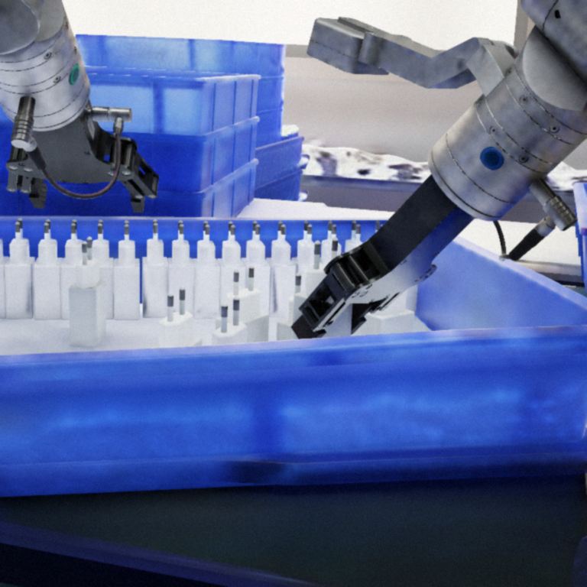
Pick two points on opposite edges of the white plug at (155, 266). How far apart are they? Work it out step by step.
True span ~ 8.9 cm
Edge pixels: (155, 219), (155, 317)
Span in the image = 317 - 219 = 98 px
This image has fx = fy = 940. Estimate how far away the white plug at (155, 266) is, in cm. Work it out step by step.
Distance = focal length * true span / span in the image = 940 * 8.9 / 98 = 85.4 cm
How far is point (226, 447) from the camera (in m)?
0.528
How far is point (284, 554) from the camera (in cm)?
46.8
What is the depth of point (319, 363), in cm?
50.7
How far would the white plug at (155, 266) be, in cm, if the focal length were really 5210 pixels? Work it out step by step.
Distance = focal length * true span / span in the image = 5210 * 8.9 / 98 = 473.2 cm
